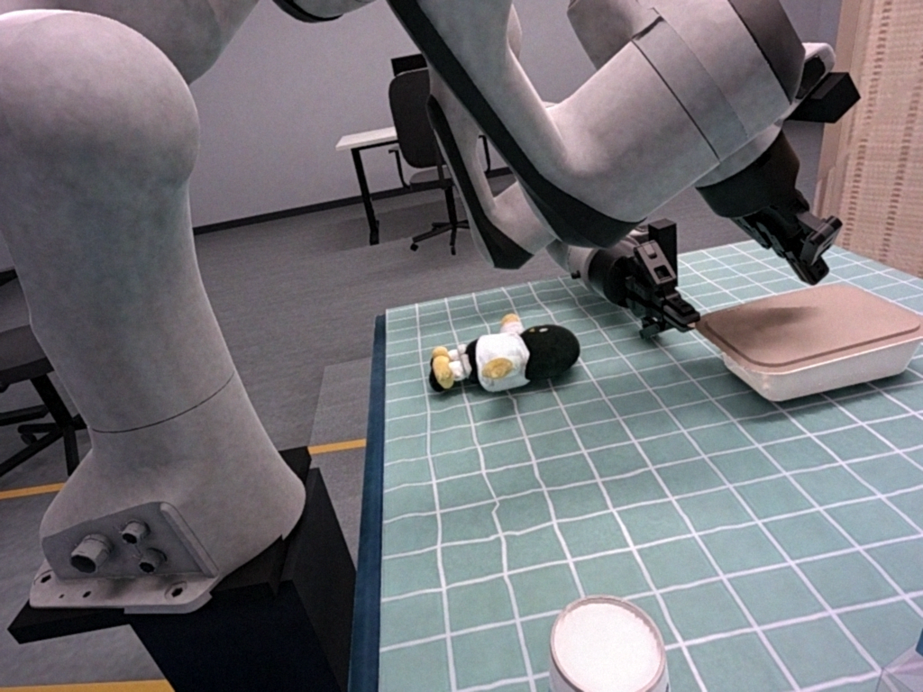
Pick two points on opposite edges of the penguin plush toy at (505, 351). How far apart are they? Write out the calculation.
Real span: about 17.0 cm
Opposite edges: (430, 371), (574, 334)
Span in pixels = sqrt((574 - 430)^2 + (371 - 334)^2) = 149 px
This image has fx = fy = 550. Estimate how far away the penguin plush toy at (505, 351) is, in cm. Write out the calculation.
Distance = focal length * real span / span in pixels = 550 * 17.0 / 149 = 62.8 cm
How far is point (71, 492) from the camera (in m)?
0.42
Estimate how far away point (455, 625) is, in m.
0.38
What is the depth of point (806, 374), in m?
0.51
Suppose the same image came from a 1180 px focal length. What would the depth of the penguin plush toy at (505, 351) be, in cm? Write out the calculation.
Distance = focal length * real span / span in pixels = 1180 * 17.0 / 149 = 134.6 cm
